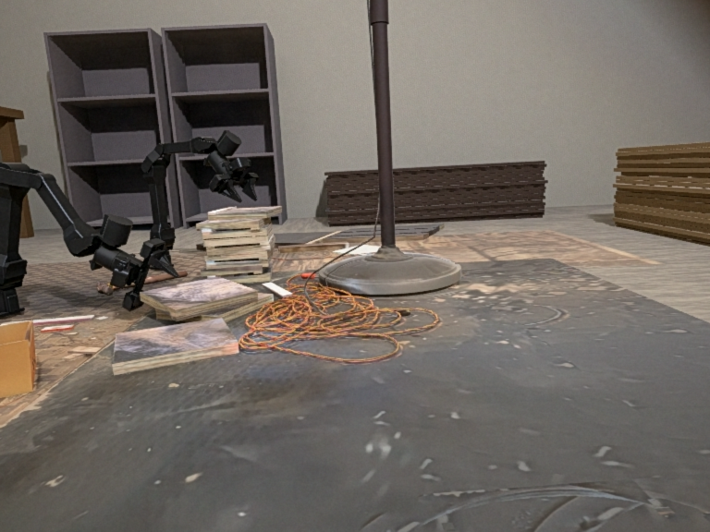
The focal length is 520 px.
How far off is the point at (351, 235) from whoever took this picture? Report lengths in feet. Roughly is fine. Write numbers in words.
Answer: Eight feet
Which sits further from the lens, the tangled extension cord at (403, 310) or the marbled board at (143, 342)?
Answer: The tangled extension cord
Give me the depth of the point at (381, 100). Report lengths in feet. Roughly is fine. Write numbers in words.
Answer: Five feet
